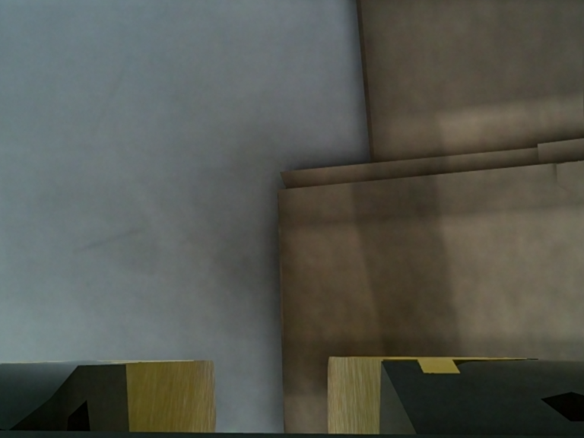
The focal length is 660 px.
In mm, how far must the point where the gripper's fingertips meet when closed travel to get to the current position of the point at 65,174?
64

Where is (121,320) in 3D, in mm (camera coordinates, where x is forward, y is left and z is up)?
(158, 41, -24)

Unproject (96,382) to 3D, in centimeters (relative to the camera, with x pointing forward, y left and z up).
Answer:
(5.8, 1.7, -1.4)

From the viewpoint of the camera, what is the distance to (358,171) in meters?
0.115

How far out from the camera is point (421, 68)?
0.106 m

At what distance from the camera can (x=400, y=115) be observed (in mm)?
110

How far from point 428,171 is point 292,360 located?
4.9cm

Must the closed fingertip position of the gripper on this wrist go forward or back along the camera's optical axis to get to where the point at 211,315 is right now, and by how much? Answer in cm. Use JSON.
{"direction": "forward", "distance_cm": 2.2}

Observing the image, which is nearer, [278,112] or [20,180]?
[278,112]

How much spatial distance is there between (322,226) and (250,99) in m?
0.027

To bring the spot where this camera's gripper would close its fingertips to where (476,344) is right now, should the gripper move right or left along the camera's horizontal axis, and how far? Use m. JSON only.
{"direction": "right", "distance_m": 0.037}

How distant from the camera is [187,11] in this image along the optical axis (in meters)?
0.116

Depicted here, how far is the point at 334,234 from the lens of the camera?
0.116 m

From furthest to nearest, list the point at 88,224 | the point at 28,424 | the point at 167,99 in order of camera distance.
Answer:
the point at 88,224
the point at 167,99
the point at 28,424

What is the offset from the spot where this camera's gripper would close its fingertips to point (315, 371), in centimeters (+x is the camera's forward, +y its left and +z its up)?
(0.6, -0.9, 0.4)

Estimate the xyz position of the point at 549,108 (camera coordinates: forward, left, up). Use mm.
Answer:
(103, -40, 17)

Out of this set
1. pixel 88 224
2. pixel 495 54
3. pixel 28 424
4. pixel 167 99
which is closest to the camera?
pixel 28 424

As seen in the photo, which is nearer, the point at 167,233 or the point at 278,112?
the point at 278,112

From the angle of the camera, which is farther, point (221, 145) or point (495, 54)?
point (221, 145)

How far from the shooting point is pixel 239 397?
16.0 cm

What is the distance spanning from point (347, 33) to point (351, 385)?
5.8 cm

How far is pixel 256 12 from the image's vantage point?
4.45 inches

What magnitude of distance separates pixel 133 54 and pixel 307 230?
0.152 ft

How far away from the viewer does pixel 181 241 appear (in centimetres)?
14.1

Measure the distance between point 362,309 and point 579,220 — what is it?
4.1 cm

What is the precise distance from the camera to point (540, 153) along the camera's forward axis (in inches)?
4.07
